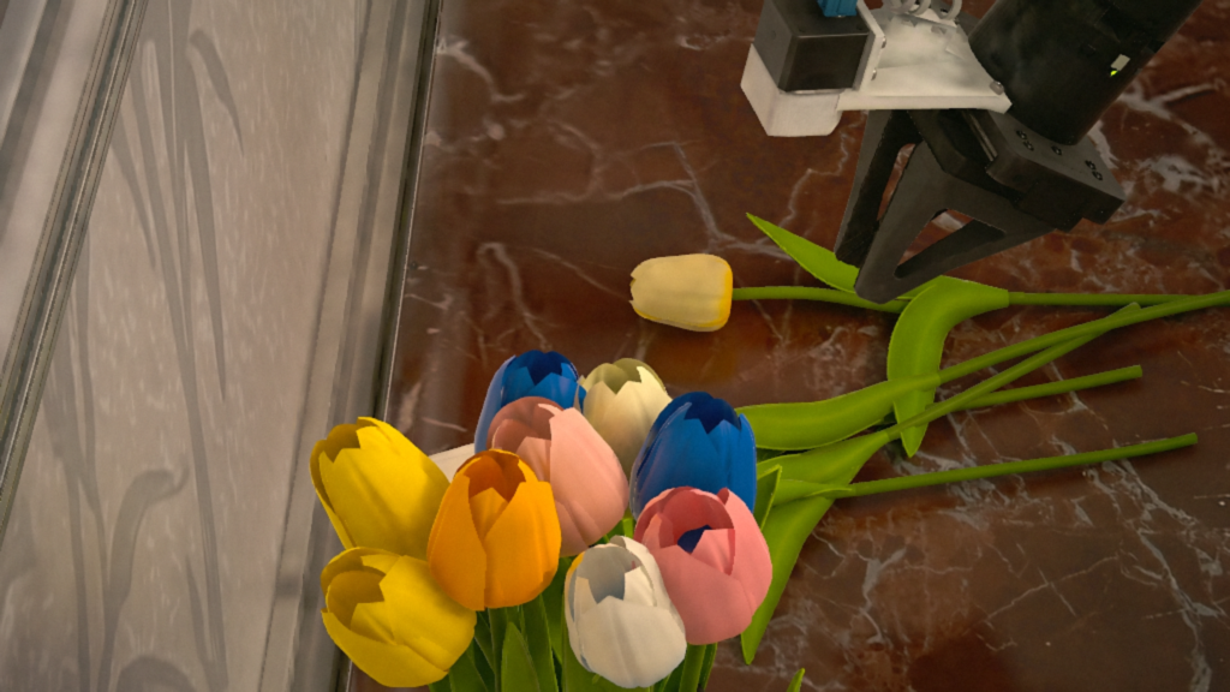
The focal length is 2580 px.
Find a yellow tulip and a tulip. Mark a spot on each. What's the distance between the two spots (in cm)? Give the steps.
Yellow tulip: pixel (378, 592), depth ≈ 71.1 cm
Tulip: pixel (804, 428), depth ≈ 110.8 cm
Offset across the image ≈ 15.0 cm
Depth offset = 110.8 − 71.1 = 39.7 cm
Straight-line distance = √(offset across the image² + depth offset²) = √(15.0² + 39.7²) = 42.4 cm
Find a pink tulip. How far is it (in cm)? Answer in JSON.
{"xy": [708, 592], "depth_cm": 68.6}
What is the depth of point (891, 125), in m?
0.985
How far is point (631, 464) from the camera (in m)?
0.738
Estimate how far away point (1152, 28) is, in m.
0.932
